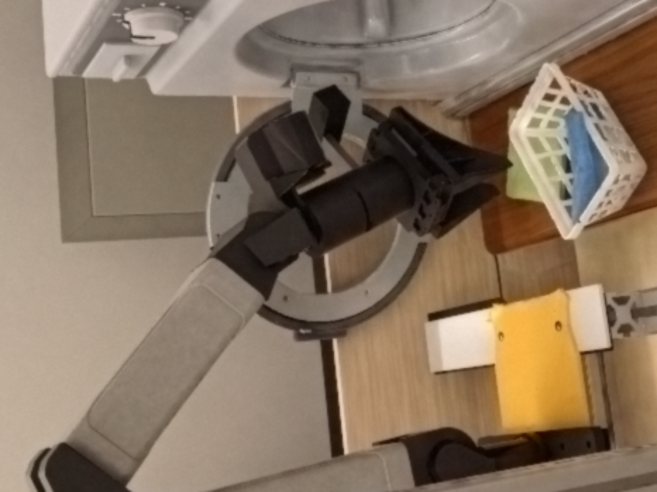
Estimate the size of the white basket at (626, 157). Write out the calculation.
Physical size ≈ 14.9 cm
Edges: (532, 84), (612, 212)
Size in the image = √((612 − 532)² + (212 − 84)²) = 151 px
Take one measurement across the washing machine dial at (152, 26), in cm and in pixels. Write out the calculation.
Physical size ≈ 4.7 cm
Edges: (124, 26), (180, 26)
Size in the image = 180 − 124 = 56 px
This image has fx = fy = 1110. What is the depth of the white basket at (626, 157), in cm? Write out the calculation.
Depth = focal length × physical size / size in the image = 1110 × 14.9 / 151 = 109.5 cm
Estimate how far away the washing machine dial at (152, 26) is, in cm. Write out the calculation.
Depth = focal length × physical size / size in the image = 1110 × 4.7 / 56 = 93.2 cm
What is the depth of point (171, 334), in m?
0.856
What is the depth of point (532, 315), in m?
1.034
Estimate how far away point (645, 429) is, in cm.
125.1
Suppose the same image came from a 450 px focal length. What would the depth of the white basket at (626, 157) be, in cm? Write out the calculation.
Depth = focal length × physical size / size in the image = 450 × 14.9 / 151 = 44.4 cm
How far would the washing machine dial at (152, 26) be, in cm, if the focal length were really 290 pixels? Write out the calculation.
Depth = focal length × physical size / size in the image = 290 × 4.7 / 56 = 24.3 cm
